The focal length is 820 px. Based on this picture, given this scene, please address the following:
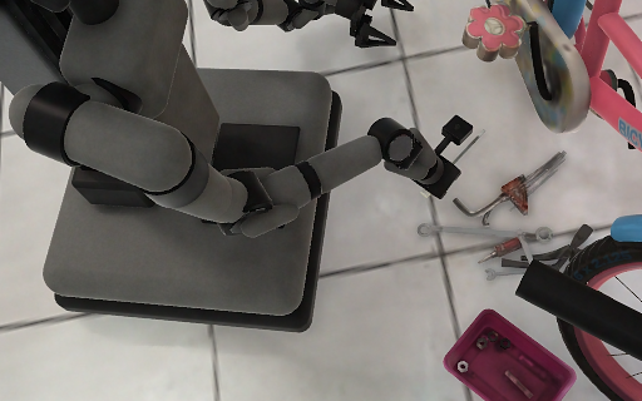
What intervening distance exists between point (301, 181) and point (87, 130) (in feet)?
1.267

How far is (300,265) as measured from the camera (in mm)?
1392

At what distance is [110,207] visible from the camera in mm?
1470

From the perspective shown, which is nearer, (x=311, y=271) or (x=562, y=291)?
(x=562, y=291)

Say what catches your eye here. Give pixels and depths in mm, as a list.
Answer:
- pink plastic tray [542, 369]: 1421 mm
- long silver combination wrench [473, 229]: 1543 mm

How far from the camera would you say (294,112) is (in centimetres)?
149.6

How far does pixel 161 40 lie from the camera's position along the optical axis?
3.497 ft

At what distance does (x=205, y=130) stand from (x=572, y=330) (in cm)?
67.9

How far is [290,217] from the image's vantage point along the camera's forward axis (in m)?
1.261

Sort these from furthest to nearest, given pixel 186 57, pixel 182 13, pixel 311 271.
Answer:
pixel 311 271 > pixel 186 57 > pixel 182 13

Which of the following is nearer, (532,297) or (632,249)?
(532,297)

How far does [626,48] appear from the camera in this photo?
118.0 centimetres

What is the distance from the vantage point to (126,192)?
1398 mm

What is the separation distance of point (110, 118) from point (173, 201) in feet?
0.415

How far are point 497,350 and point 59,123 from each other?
0.856 meters

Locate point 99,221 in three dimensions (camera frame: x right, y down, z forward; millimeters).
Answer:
(-396, 37, 1462)

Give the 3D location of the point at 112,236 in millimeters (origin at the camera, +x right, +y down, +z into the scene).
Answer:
(-369, 63, 1445)

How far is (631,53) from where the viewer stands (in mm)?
1170
